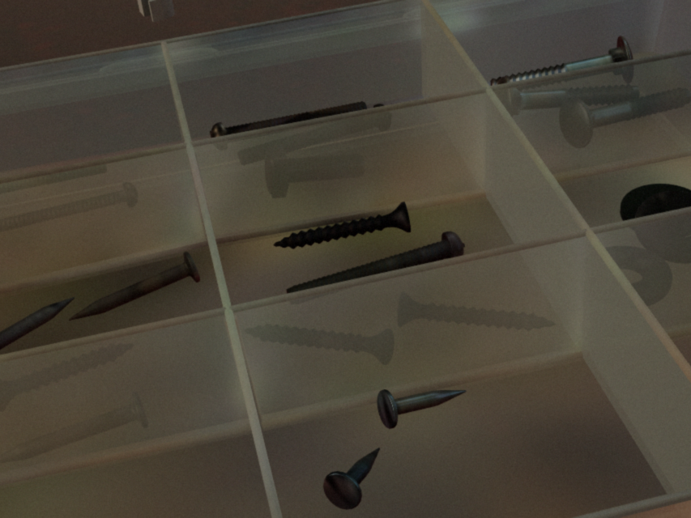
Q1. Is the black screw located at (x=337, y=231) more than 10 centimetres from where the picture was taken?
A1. yes

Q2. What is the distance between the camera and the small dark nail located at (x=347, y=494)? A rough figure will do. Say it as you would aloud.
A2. seventeen centimetres

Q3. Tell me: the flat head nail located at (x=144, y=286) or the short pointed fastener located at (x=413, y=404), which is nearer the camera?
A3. the short pointed fastener

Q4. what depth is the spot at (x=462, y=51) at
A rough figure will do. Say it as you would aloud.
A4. twenty-three centimetres

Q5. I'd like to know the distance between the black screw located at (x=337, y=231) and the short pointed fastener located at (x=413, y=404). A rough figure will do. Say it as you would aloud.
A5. five centimetres

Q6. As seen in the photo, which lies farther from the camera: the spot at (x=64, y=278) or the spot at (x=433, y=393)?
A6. the spot at (x=64, y=278)

